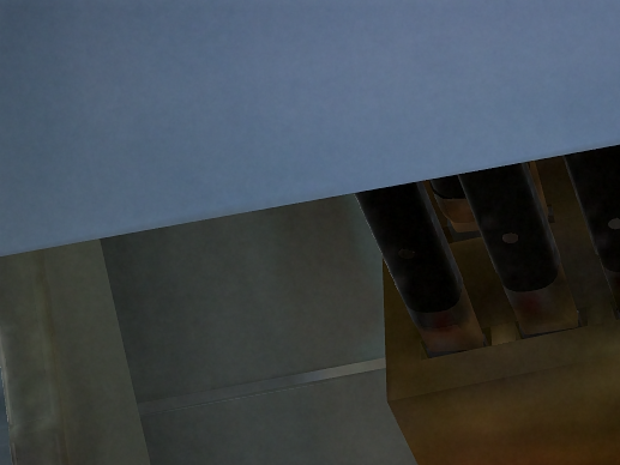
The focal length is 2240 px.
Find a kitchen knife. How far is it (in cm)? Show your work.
Pixel: (422, 295)
Endpoints: (393, 281), (453, 256)
Size in the image = √((453 - 393)² + (281 - 256)²) = 65 px
True size ≈ 1.0 cm
Depth = focal length · true size / size in the image = 2240 · 1.0 / 65 = 34.5 cm
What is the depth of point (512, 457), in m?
0.38
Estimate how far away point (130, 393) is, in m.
0.62
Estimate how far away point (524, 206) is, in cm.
33.5
